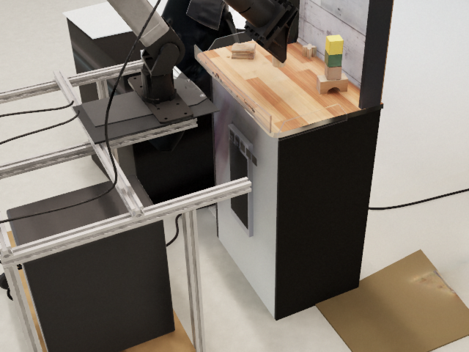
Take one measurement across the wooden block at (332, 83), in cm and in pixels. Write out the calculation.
True size ≈ 6.5 cm
Opposite edges: (316, 85), (348, 82)
Size in pixels = √((348 − 316)² + (85 − 82)²) = 32 px
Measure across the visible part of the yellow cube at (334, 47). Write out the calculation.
True size ≈ 4.0 cm
Opposite edges: (334, 35), (334, 55)
Size in pixels = 55 − 35 = 20 px
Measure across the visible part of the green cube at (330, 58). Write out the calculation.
True size ≈ 3.6 cm
Opposite edges: (324, 58), (342, 59)
Size in pixels = √((342 − 324)² + (59 − 58)²) = 18 px
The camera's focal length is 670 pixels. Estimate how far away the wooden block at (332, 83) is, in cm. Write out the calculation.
Depth = focal length × true size / size in pixels = 670 × 6.5 / 32 = 136.1 cm
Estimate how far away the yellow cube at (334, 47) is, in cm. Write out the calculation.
Depth = focal length × true size / size in pixels = 670 × 4.0 / 20 = 134.0 cm
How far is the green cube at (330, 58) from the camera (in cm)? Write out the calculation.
Depth = focal length × true size / size in pixels = 670 × 3.6 / 18 = 134.0 cm
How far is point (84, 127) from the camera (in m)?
1.277
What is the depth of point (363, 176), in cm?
146.6
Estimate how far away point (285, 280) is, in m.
1.542
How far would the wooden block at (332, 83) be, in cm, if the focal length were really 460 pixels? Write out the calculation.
Depth = focal length × true size / size in pixels = 460 × 6.5 / 32 = 93.4 cm
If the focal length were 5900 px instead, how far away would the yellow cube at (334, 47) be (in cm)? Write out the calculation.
Depth = focal length × true size / size in pixels = 5900 × 4.0 / 20 = 1180.0 cm
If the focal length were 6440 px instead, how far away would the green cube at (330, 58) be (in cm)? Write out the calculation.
Depth = focal length × true size / size in pixels = 6440 × 3.6 / 18 = 1288.0 cm
